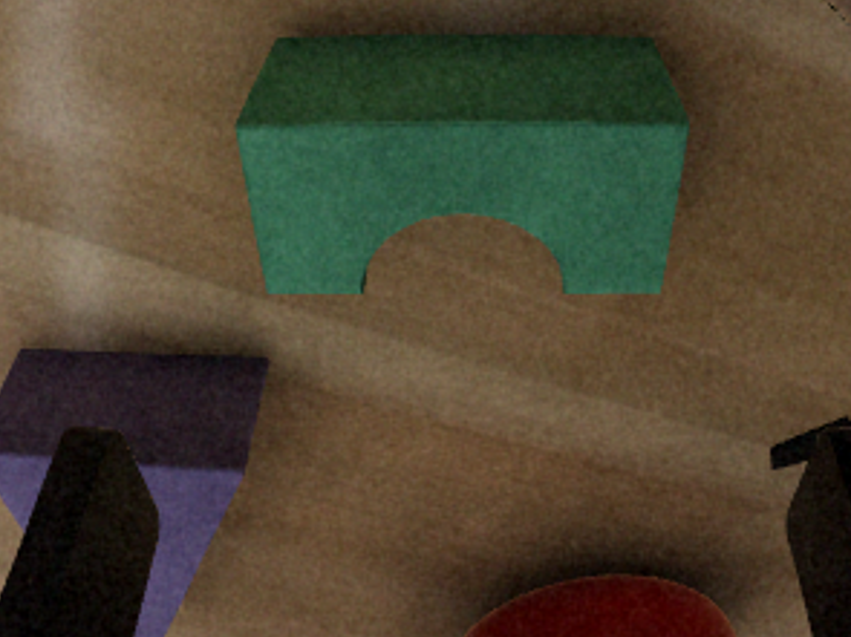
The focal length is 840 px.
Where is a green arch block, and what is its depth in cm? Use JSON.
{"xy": [428, 148], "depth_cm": 13.2}
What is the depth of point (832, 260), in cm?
19.5
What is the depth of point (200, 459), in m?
0.18
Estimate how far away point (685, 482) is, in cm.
25.2
